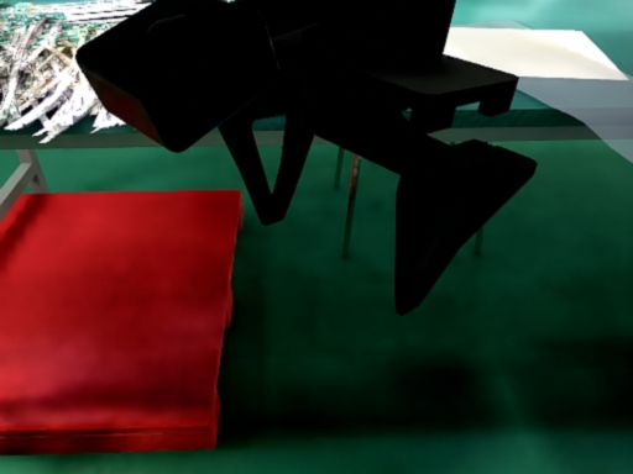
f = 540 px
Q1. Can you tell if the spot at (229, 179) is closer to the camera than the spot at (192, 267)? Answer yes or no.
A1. no

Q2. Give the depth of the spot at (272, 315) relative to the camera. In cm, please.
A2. 144cm

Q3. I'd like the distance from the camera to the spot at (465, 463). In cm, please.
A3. 111cm

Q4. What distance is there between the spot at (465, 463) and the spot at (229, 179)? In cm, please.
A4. 129cm

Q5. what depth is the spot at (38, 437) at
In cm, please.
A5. 108cm

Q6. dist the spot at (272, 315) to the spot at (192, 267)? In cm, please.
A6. 25cm

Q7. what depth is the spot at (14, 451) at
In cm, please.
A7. 111cm

